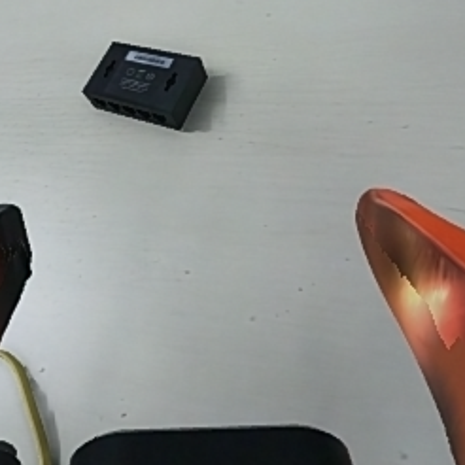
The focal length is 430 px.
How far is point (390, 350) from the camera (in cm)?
22.6
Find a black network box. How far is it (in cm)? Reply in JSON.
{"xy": [152, 74], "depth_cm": 32.7}
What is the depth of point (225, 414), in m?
0.233
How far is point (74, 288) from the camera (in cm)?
29.0
